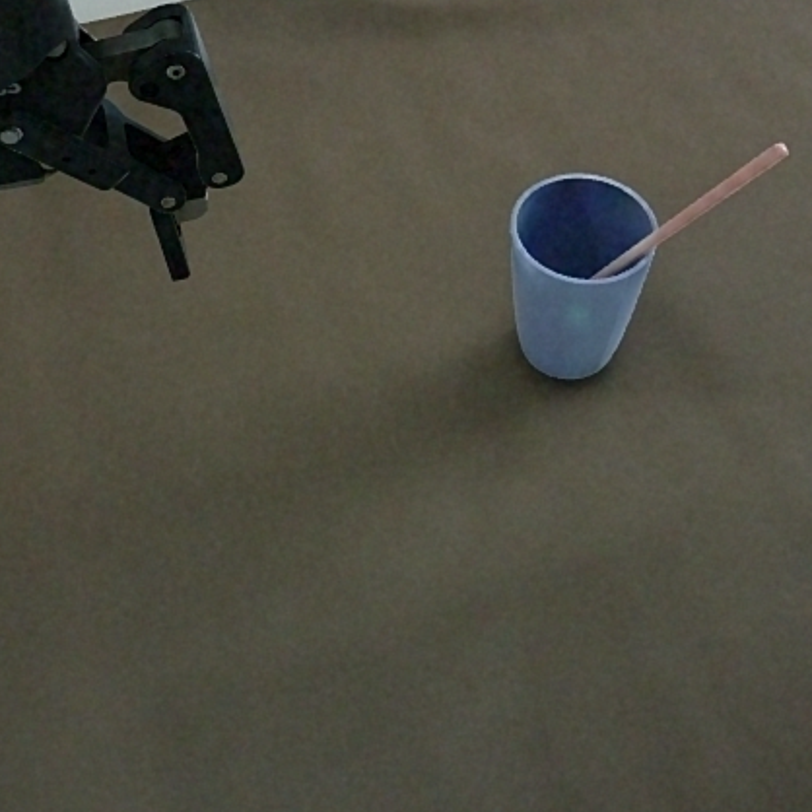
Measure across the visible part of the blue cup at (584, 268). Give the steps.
Real size ≈ 11.6 cm
Opposite edges: (584, 175), (584, 376)
Size in the image = 376 - 175 = 201 px
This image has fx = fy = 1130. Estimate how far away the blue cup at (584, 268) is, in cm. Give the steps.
Depth = focal length × real size / size in the image = 1130 × 11.6 / 201 = 65.2 cm
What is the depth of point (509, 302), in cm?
70.1
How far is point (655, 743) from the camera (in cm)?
53.2
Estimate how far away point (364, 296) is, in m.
0.699
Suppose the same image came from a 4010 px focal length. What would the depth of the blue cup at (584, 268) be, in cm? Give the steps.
Depth = focal length × real size / size in the image = 4010 × 11.6 / 201 = 231.4 cm
